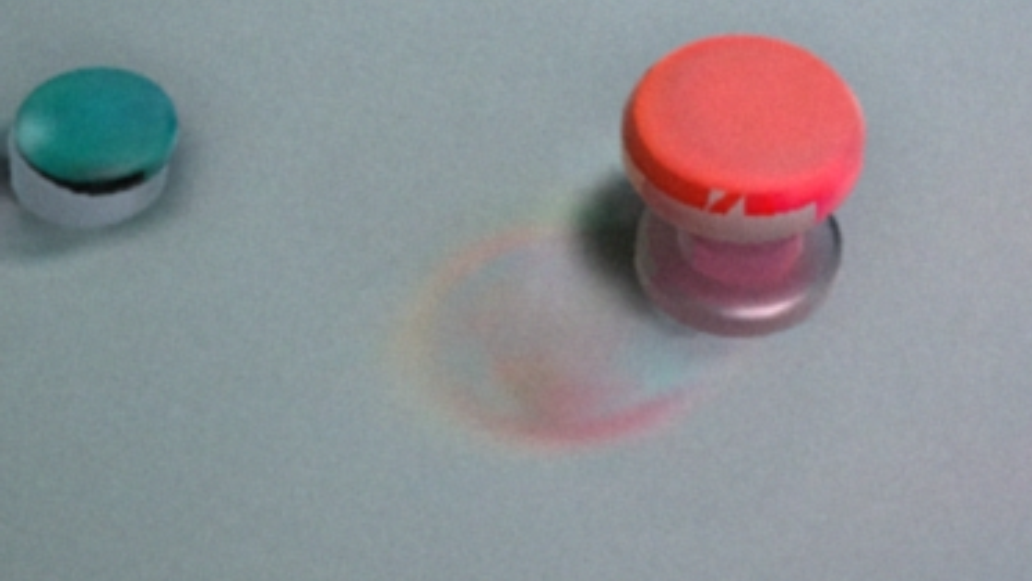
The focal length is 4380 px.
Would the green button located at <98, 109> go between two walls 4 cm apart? Yep
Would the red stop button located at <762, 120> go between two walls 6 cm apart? Yep
